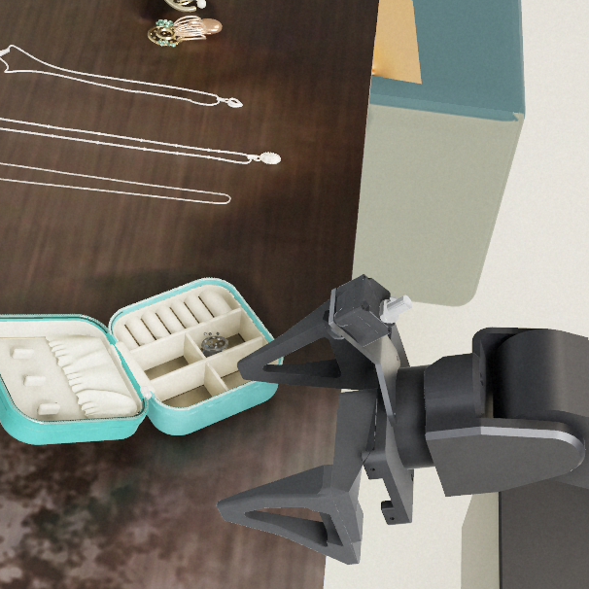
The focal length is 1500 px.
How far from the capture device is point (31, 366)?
0.941 m

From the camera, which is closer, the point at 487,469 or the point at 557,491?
the point at 487,469

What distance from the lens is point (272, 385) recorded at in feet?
3.204

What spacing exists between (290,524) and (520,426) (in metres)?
0.140

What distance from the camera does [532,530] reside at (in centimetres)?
148.3

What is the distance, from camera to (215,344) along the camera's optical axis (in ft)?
3.266

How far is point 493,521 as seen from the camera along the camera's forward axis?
4.985ft

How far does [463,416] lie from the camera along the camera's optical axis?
2.604 ft

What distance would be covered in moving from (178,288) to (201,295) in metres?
0.019

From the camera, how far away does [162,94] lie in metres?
1.185

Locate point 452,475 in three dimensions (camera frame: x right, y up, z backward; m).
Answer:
(0.086, -0.098, -0.814)

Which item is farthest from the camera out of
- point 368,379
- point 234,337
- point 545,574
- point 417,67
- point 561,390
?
point 417,67

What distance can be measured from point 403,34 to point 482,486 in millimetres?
895

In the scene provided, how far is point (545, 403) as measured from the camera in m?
0.784

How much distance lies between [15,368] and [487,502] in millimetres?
760

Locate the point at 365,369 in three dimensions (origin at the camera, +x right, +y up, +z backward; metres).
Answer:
(0.042, -0.045, -0.894)

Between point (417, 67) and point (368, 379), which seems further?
point (417, 67)
